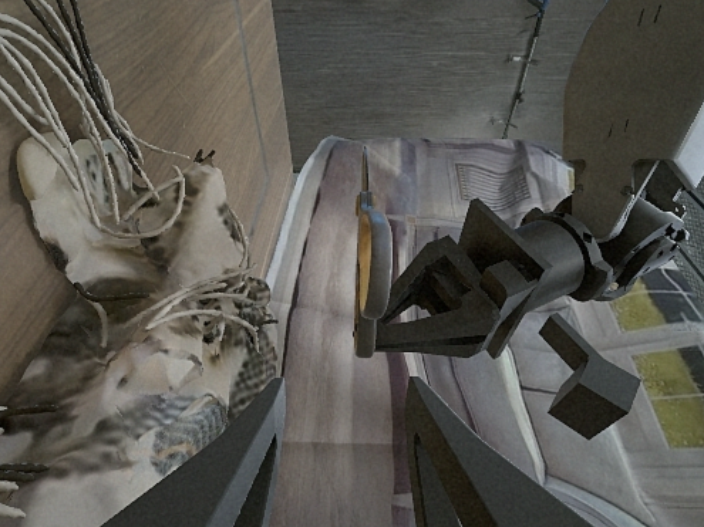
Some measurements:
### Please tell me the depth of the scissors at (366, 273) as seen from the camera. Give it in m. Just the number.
0.210

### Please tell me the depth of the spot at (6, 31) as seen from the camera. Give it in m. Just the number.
0.184

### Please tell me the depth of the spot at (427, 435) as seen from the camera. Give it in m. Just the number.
0.087

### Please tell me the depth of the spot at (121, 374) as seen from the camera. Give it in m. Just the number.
0.180

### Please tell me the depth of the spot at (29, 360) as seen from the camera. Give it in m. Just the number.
0.208

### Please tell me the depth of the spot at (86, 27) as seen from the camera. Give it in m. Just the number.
0.245

